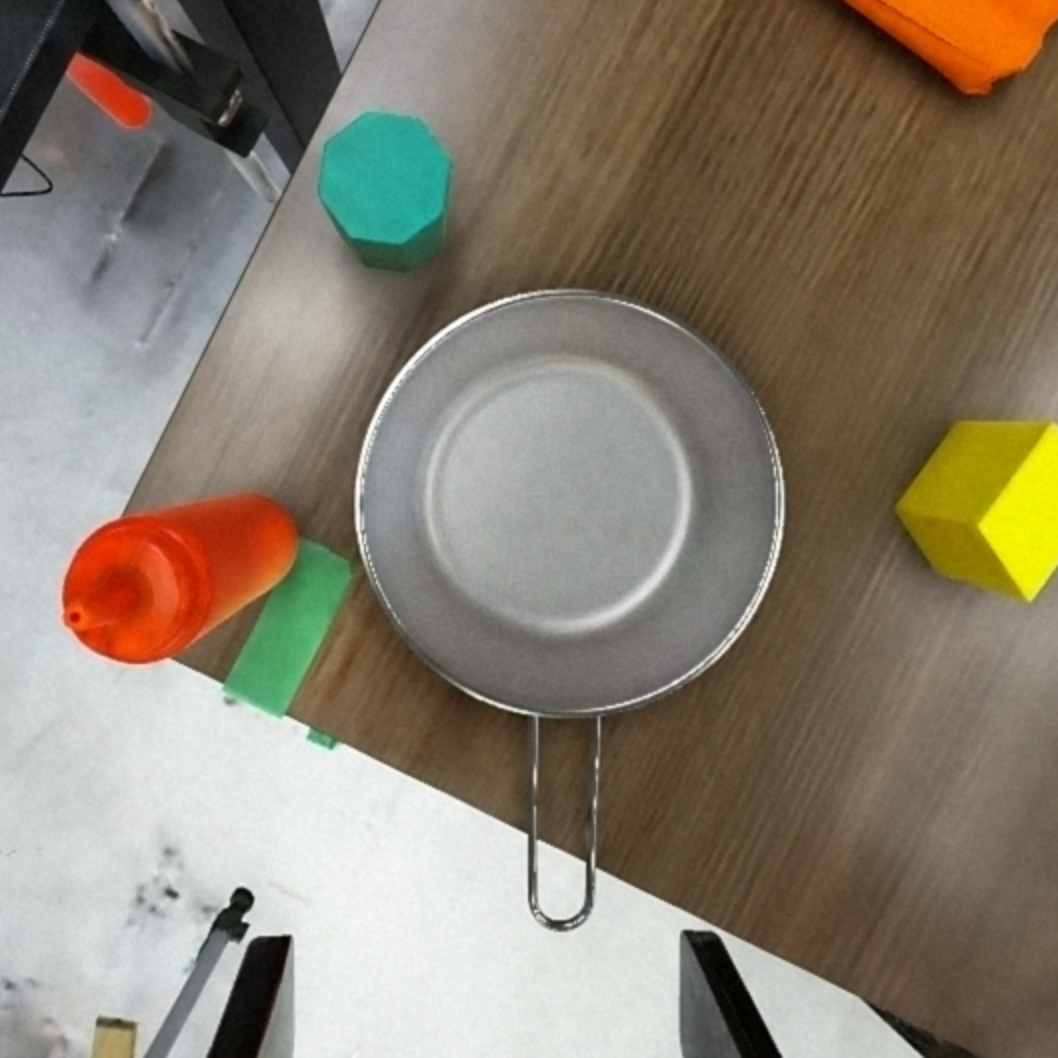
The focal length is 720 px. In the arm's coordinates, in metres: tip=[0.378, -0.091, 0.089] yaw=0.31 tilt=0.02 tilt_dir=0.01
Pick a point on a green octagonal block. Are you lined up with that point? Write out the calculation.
Green octagonal block: pixel (393, 209)
Going straight down, the gripper lands at: (463, 693)
Error right in the picture: about -0.023 m
Error up in the picture: about 0.158 m
Picture right, in the arm's axes = (cos(yaw), sin(yaw)) = (cos(0.31), sin(0.31)) = (0.952, 0.305)
Picture up, in the arm's axes = (-sin(yaw), cos(yaw)) = (-0.305, 0.952)
Move = error right * picture right + error up * picture up = -0.023 * (0.952, 0.305) + 0.158 * (-0.305, 0.952) = (-0.070, 0.143) m
New position = tip + move = (0.378, -0.091) + (-0.070, 0.143) = (0.308, 0.052) m
Distance to move = sqrt((-0.070)^2 + 0.143^2) = 0.159 m
Lined up (within 0.02 m)? 0.159 >= 0.02, so no
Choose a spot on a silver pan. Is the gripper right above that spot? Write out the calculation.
Silver pan: pixel (599, 419)
Going straight down, the gripper lands at: (463, 693)
Error right in the picture: about 0.047 m
Error up in the picture: about 0.096 m
Picture right, in the arm's axes = (cos(yaw), sin(yaw)) = (cos(0.31), sin(0.31)) = (0.952, 0.305)
Picture up, in the arm's axes = (-sin(yaw), cos(yaw)) = (-0.305, 0.952)
Move = error right * picture right + error up * picture up = 0.047 * (0.952, 0.305) + 0.096 * (-0.305, 0.952) = (0.015, 0.106) m
New position = tip + move = (0.378, -0.091) + (0.015, 0.106) = (0.393, 0.015) m
Distance to move = sqrt(0.015^2 + 0.106^2) = 0.107 m
Lined up (within 0.02 m)? 0.107 >= 0.02, so no
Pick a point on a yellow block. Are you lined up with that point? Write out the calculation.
Yellow block: pixel (981, 527)
Going straight down, the gripper lands at: (463, 693)
Error right in the picture: about 0.152 m
Error up in the picture: about 0.065 m
Picture right, in the arm's axes = (cos(yaw), sin(yaw)) = (cos(0.31), sin(0.31)) = (0.952, 0.305)
Picture up, in the arm's axes = (-sin(yaw), cos(yaw)) = (-0.305, 0.952)
Move = error right * picture right + error up * picture up = 0.152 * (0.952, 0.305) + 0.065 * (-0.305, 0.952) = (0.125, 0.108) m
New position = tip + move = (0.378, -0.091) + (0.125, 0.108) = (0.503, 0.017) m
Distance to move = sqrt(0.125^2 + 0.108^2) = 0.165 m
Lined up (within 0.02 m)? 0.165 >= 0.02, so no
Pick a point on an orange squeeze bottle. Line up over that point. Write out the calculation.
Orange squeeze bottle: pixel (171, 563)
Going straight down, the gripper lands at: (463, 693)
Error right in the picture: about -0.068 m
Error up in the picture: about 0.065 m
Picture right, in the arm's axes = (cos(yaw), sin(yaw)) = (cos(0.31), sin(0.31)) = (0.952, 0.305)
Picture up, in the arm's axes = (-sin(yaw), cos(yaw)) = (-0.305, 0.952)
Move = error right * picture right + error up * picture up = -0.068 * (0.952, 0.305) + 0.065 * (-0.305, 0.952) = (-0.085, 0.041) m
New position = tip + move = (0.378, -0.091) + (-0.085, 0.041) = (0.293, -0.050) m
Distance to move = sqrt((-0.085)^2 + 0.041^2) = 0.094 m
Lined up before the move (within 0.02 m)? 0.094 >= 0.02, so no
